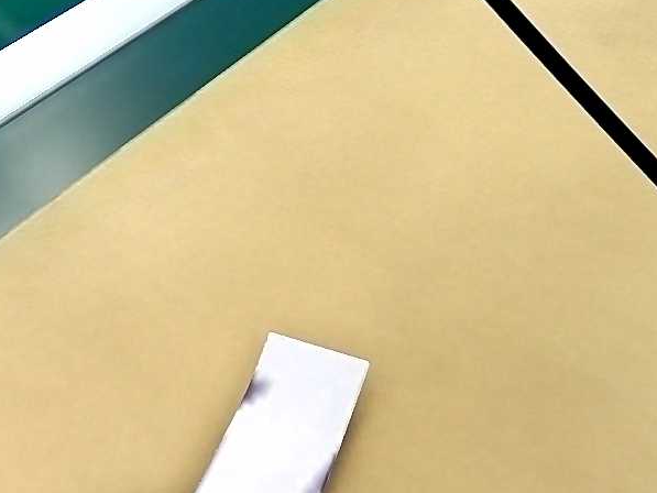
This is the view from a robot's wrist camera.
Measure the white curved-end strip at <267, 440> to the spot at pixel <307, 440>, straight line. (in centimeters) 1.0 cm.
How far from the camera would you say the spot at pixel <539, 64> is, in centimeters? 39.4 cm.
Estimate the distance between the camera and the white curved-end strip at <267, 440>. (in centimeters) 25.6 cm.
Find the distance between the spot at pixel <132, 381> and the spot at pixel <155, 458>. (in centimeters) 2.7 cm.
